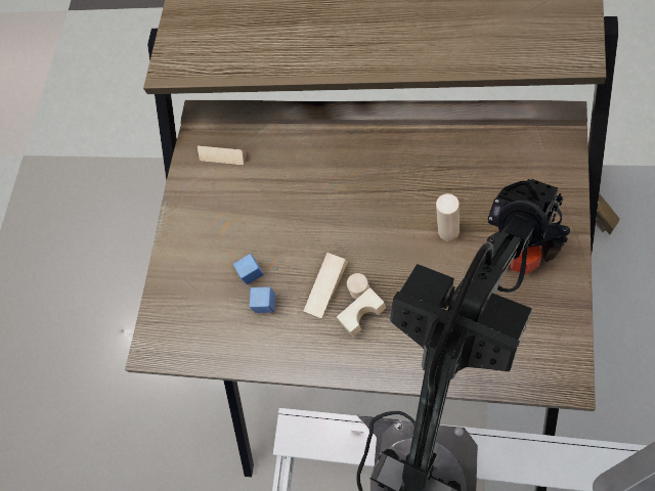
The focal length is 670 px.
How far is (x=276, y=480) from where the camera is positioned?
89.1cm

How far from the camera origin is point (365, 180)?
1007 millimetres

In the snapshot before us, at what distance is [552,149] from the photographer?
0.973 meters

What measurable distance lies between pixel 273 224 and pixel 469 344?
52.5 cm

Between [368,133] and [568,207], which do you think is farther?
[368,133]

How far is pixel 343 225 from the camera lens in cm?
98.6

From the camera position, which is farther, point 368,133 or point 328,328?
point 368,133

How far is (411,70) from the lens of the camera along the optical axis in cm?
90.8

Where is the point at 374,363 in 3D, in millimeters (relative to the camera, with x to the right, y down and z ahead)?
(63, 159, 903)

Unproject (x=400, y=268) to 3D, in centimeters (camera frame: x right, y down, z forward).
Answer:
(10.3, 3.2, 94.6)

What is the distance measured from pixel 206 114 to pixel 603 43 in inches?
23.82

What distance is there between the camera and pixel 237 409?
146.1 centimetres

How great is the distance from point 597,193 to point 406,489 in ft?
1.730

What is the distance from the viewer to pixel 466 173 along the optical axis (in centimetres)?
98.3

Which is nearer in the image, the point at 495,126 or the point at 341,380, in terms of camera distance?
the point at 341,380

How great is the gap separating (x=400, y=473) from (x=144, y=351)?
0.436 metres

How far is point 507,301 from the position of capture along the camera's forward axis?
547mm
